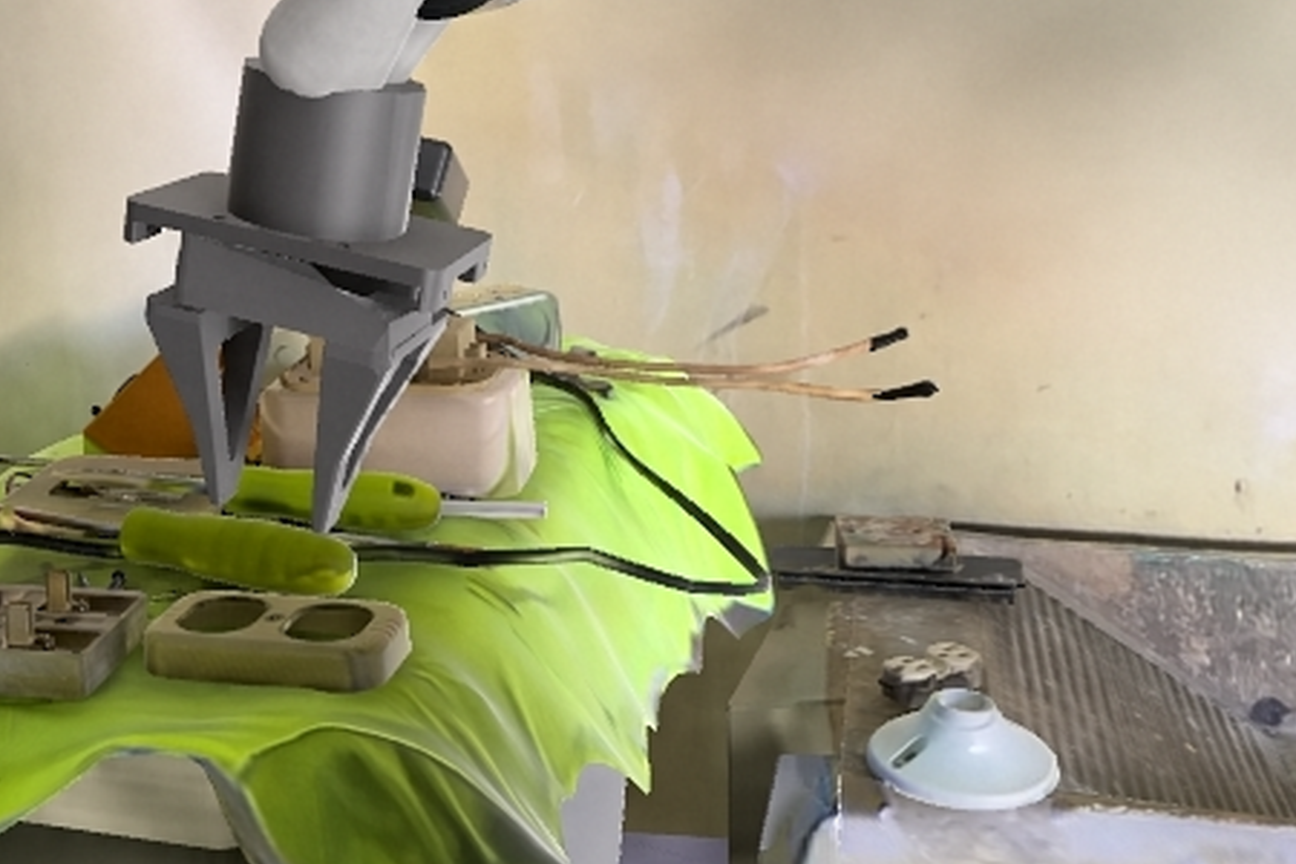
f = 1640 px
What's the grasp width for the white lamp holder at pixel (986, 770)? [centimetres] About 10.2 cm.
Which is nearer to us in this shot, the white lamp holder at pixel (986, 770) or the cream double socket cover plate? The cream double socket cover plate.
